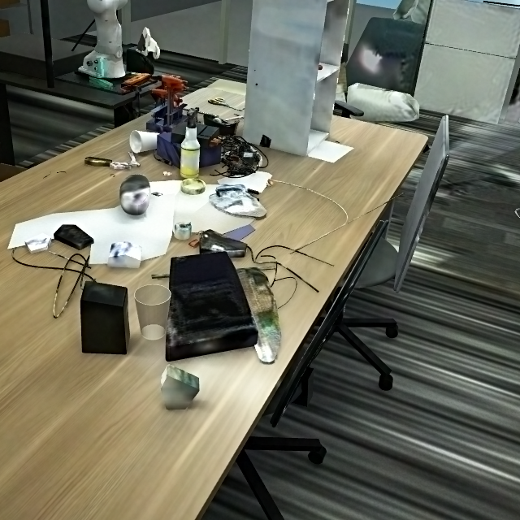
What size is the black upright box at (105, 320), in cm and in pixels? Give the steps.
Real size ≈ 16.6 cm
Endpoints: (105, 283), (105, 354)
Size in the image = 354 − 283 = 71 px
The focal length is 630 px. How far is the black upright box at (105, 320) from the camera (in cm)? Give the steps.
Distance from the camera = focal length × real size / size in the image = 630 × 16.6 / 71 = 147.3 cm
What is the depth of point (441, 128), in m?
2.227
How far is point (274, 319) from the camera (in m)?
1.605
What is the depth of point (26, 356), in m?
1.418
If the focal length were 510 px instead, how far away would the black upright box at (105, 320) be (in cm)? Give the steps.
Distance from the camera = focal length × real size / size in the image = 510 × 16.6 / 71 = 119.2 cm
